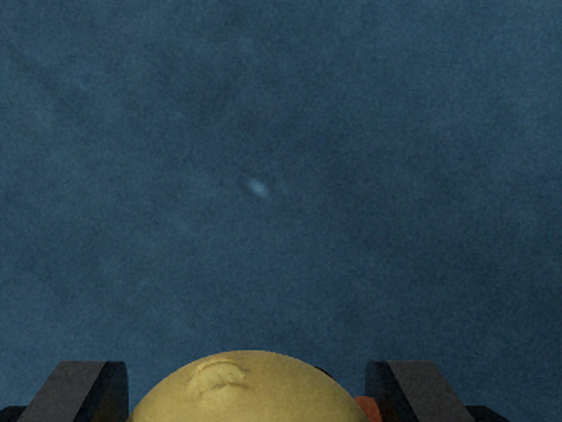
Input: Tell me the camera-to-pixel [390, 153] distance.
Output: Around 22.2cm.
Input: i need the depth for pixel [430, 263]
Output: Pixel [430, 263] sits about 23.2cm away.
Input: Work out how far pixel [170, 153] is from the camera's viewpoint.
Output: I'd estimate 22.0cm.
